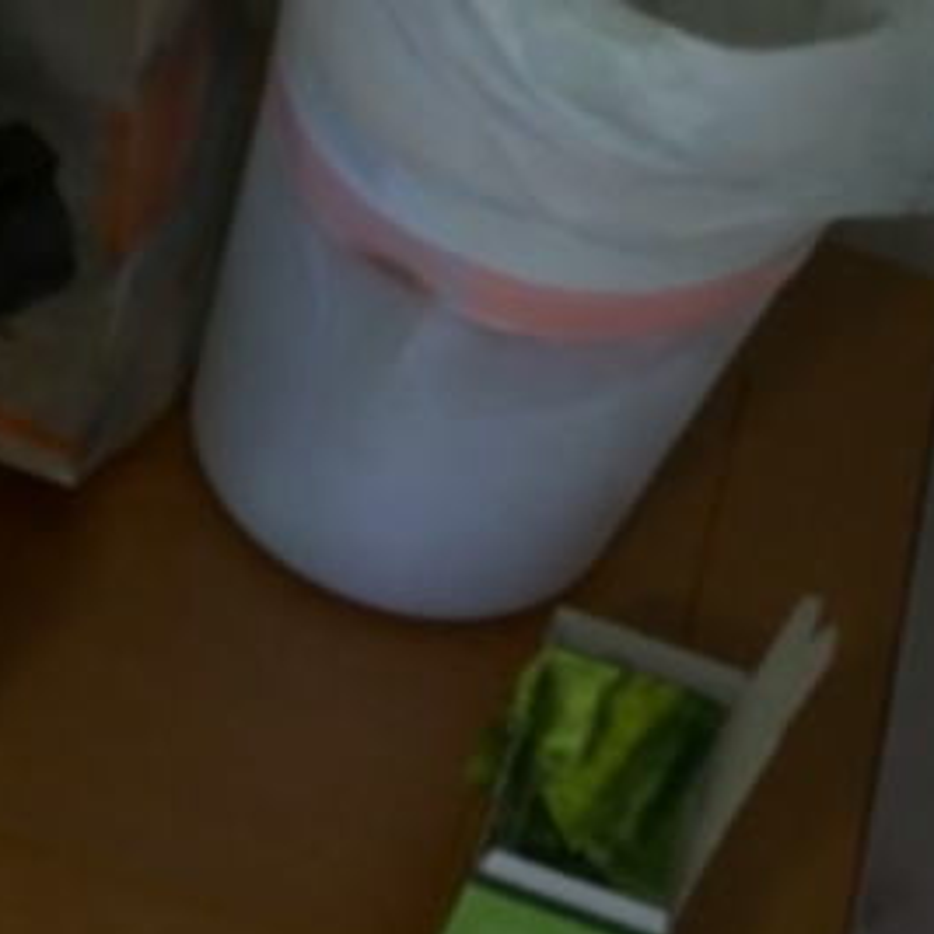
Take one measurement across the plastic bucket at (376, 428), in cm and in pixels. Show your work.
Real size ~ 16.3 cm
Opposite edges: (220, 274), (643, 486)
Size in the image = sqrt((643 - 220)**2 + (486 - 274)**2) = 473 px
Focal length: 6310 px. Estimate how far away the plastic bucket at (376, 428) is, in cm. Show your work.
Depth = focal length * real size / size in the image = 6310 * 16.3 / 473 = 217.4 cm
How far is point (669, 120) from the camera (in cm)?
195.5
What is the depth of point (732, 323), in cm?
210.5
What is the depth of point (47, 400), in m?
2.182
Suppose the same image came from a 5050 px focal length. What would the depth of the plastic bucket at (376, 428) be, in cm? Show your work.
Depth = focal length * real size / size in the image = 5050 * 16.3 / 473 = 174.0 cm
